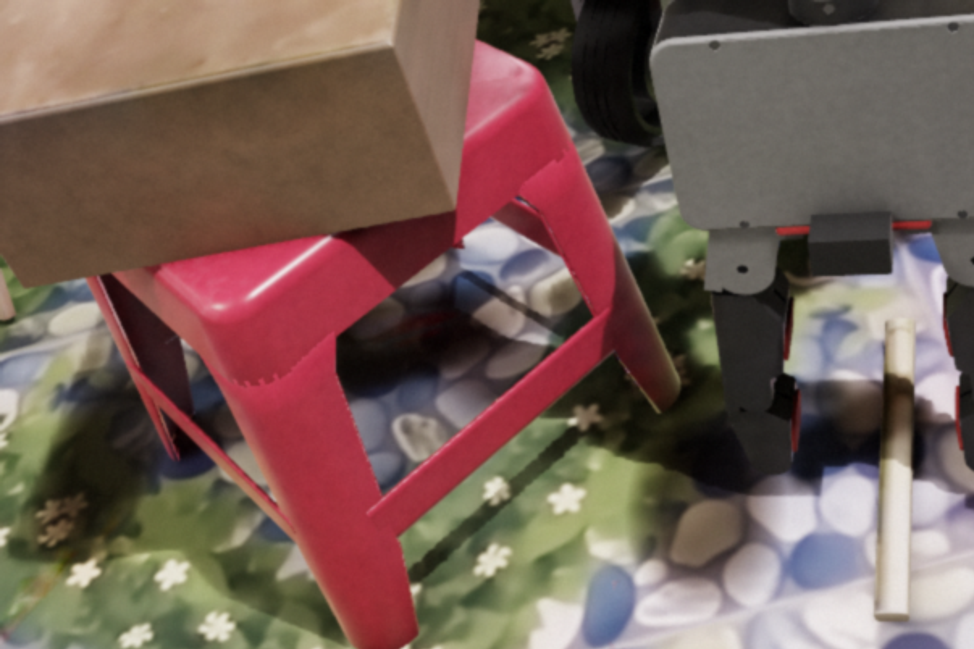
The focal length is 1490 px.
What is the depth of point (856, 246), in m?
0.736
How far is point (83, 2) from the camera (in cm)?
75.8
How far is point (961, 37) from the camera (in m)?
0.676
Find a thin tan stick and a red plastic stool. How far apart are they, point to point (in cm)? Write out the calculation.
Thin tan stick: at (890, 481), depth ≈ 88.9 cm
Red plastic stool: at (275, 386), depth ≈ 76.1 cm
Difference across the image ≈ 34.2 cm
Depth difference = 88.9 − 76.1 = 12.8 cm
Straight-line distance = √(difference across the image² + depth difference²) = √(34.2² + 12.8²) = 36.5 cm
